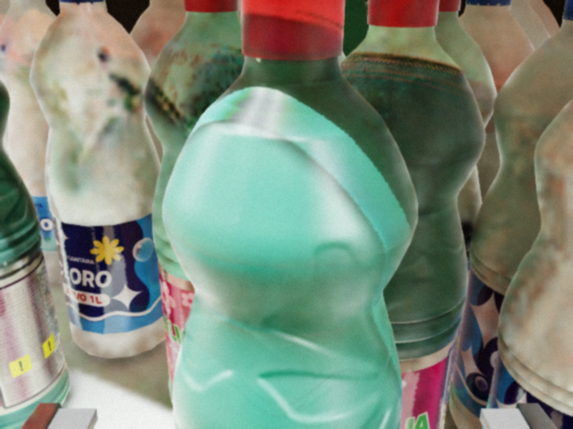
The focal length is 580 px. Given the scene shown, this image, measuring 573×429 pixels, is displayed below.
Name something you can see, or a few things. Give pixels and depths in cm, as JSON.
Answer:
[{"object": "green bottle", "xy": [270, 189], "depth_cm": 14.0}]

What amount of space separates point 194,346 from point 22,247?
0.186 metres

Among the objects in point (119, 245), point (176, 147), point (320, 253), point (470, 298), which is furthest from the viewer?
point (119, 245)

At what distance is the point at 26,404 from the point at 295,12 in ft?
0.990

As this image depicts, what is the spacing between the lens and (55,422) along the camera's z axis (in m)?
0.113

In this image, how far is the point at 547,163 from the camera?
8.10 inches

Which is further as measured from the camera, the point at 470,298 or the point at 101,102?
the point at 101,102

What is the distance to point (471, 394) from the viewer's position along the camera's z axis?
1.089 feet

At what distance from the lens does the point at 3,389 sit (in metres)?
0.331

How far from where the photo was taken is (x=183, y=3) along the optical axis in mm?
411

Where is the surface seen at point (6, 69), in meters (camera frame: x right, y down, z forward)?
(-0.210, -0.109, 0.438)

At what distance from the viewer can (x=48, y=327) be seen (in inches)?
13.77

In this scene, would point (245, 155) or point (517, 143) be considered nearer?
point (245, 155)

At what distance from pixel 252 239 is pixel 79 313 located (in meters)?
0.301

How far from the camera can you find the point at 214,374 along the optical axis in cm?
16.8

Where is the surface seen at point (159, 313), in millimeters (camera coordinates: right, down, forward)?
(-91, 71, 420)

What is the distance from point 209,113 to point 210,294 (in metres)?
0.049

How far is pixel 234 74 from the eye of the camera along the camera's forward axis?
275mm
